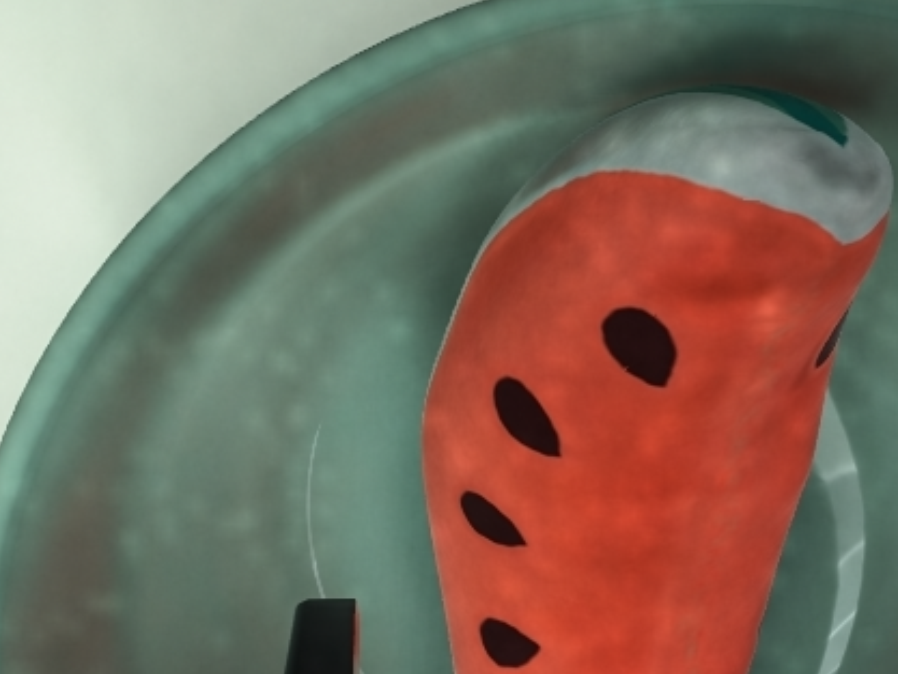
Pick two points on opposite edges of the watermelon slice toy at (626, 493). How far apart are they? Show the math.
Real size ≈ 5.1 cm
Edge pixels: (422, 431), (783, 541)
Size in pixels = √((783 - 422)² + (541 - 431)²) = 377 px
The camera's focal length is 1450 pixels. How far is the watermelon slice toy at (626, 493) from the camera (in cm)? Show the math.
Distance = focal length × real size / size in pixels = 1450 × 5.1 / 377 = 19.6 cm
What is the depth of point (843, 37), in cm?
15.1
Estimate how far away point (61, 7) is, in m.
0.23
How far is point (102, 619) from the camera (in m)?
0.18
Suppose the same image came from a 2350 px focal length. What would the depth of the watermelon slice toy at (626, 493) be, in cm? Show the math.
Distance = focal length × real size / size in pixels = 2350 × 5.1 / 377 = 31.8 cm
